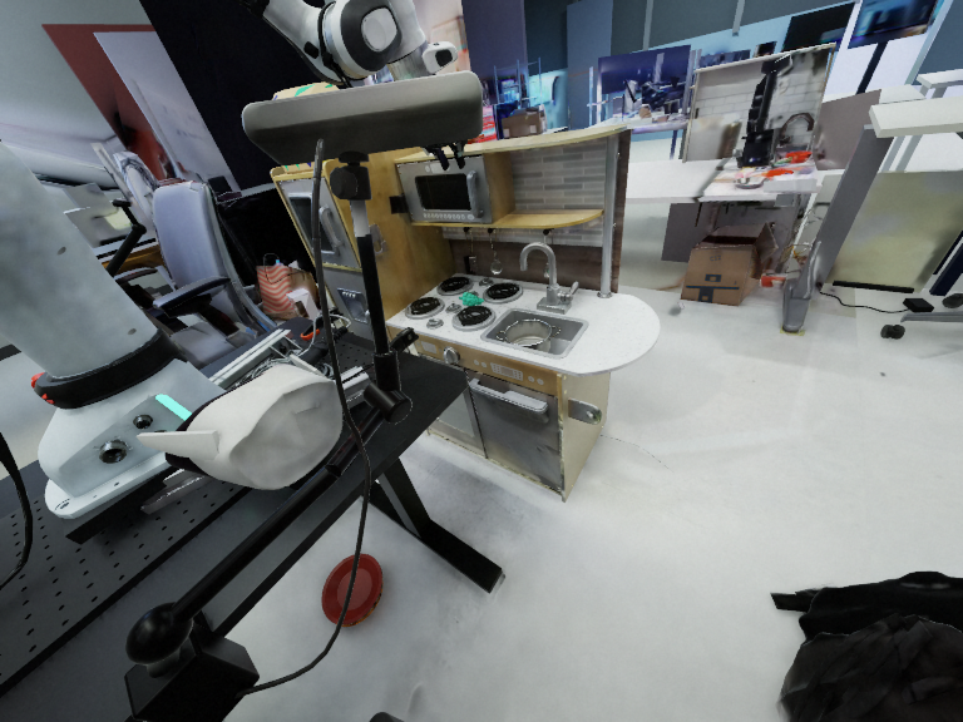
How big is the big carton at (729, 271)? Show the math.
Actual size ≈ 45.9 cm
Endpoints: (725, 304), (735, 225)
Apparent size = sqrt((735 - 725)^2 + (304 - 225)^2) = 80 px
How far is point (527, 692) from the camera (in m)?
0.778
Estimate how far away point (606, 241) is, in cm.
90.5
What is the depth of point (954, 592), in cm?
60.1
